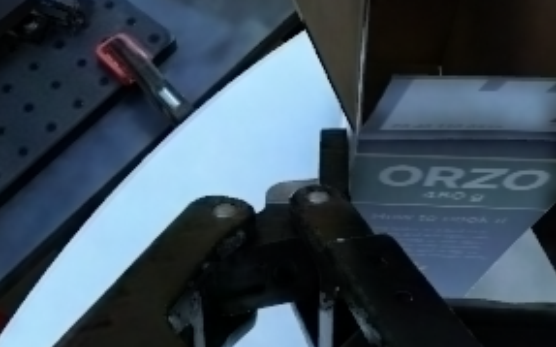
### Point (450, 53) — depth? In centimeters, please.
about 24.3 cm

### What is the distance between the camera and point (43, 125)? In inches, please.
about 17.4 in

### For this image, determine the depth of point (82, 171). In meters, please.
about 0.440 m

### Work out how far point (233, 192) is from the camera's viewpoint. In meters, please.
about 0.244 m

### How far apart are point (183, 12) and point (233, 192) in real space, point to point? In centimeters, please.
about 29.6 cm

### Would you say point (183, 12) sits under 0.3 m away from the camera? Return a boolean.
false

